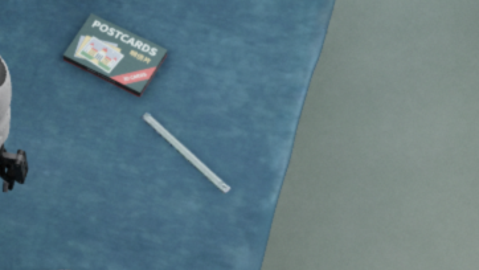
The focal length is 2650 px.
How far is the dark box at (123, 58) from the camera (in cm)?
450.8
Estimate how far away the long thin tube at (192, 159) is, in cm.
451.7
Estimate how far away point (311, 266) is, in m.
5.062
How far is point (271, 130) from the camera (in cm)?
438.0
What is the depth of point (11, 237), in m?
4.228
